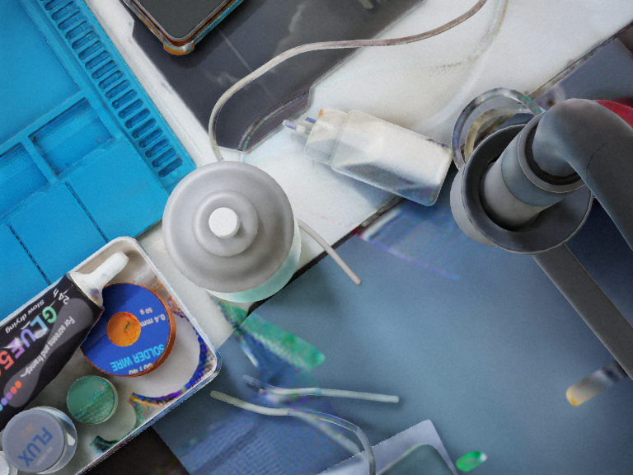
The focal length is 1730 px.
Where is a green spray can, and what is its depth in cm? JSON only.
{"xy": [251, 229], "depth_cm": 85.1}
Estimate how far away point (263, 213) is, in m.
0.858
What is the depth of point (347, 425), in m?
1.001
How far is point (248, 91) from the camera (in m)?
1.036
